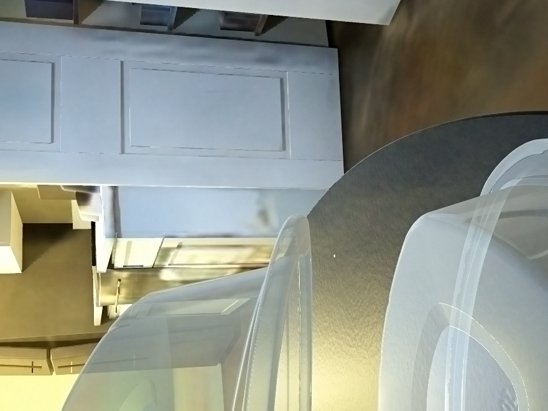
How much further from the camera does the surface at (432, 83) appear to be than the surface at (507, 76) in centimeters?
34.4 cm
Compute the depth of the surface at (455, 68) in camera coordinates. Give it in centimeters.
178.8 cm
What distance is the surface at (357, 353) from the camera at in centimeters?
44.8 cm
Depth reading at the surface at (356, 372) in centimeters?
45.1 cm
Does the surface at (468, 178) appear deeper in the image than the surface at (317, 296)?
no
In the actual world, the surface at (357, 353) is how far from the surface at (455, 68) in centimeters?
148.1 cm
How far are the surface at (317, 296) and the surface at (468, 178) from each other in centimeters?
23.5 cm
